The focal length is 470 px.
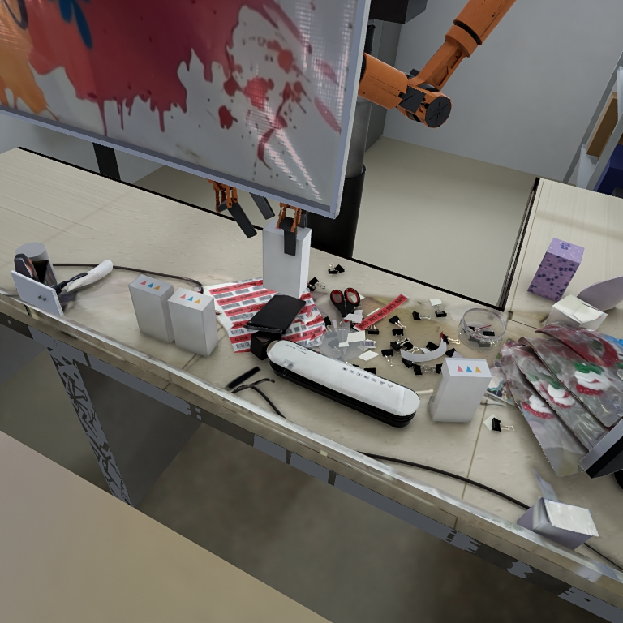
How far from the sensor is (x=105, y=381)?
46.83 inches

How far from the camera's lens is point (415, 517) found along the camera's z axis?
821 millimetres

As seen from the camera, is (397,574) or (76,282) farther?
(397,574)

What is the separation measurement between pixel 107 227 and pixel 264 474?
0.972 m

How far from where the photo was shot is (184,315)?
3.169 ft

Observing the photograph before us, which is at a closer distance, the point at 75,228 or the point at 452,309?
the point at 452,309

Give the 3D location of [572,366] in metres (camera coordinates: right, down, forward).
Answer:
(0.543, 0.114, 0.986)

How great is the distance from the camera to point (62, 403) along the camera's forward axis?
6.020ft

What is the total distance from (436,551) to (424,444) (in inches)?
32.40

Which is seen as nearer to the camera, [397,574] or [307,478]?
[397,574]

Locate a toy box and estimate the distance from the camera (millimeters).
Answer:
(294, 270), 899 millimeters

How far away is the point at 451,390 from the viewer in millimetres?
887

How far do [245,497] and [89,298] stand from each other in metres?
0.867

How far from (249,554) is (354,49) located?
1.468 meters

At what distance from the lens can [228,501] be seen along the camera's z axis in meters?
1.594

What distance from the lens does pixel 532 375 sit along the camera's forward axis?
988 millimetres

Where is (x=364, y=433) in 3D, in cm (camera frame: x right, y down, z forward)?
(10.3, 23.6, 91.6)

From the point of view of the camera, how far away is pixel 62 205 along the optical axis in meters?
1.439
